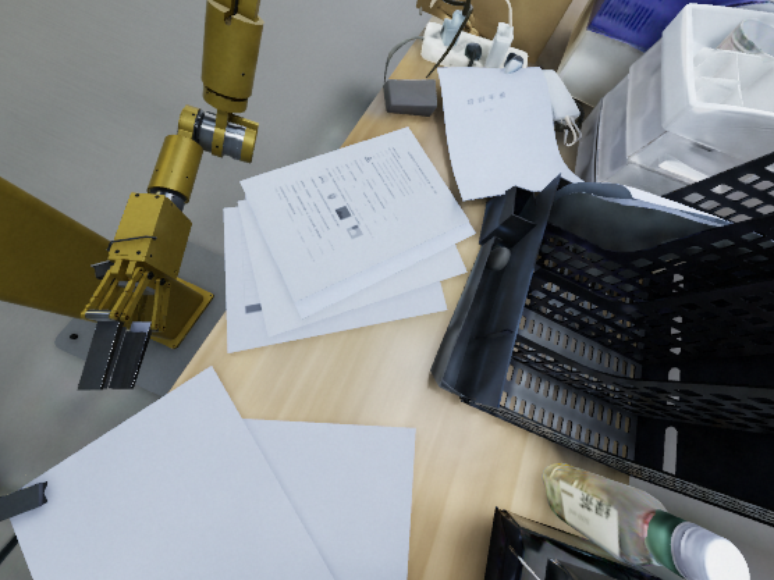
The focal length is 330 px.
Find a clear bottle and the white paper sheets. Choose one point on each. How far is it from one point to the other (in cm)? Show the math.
Clear bottle: at (574, 502), depth ≈ 35.9 cm
White paper sheets: at (322, 205), depth ≈ 50.4 cm
Difference across the image ≈ 47.4 cm
Depth difference = 50.4 − 35.9 = 14.5 cm
Total distance = √(difference across the image² + depth difference²) = √(47.4² + 14.5²) = 49.6 cm
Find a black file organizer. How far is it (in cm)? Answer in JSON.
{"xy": [739, 451], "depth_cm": 34.0}
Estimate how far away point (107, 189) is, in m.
1.19
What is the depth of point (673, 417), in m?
0.41
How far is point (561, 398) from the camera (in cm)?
46.7
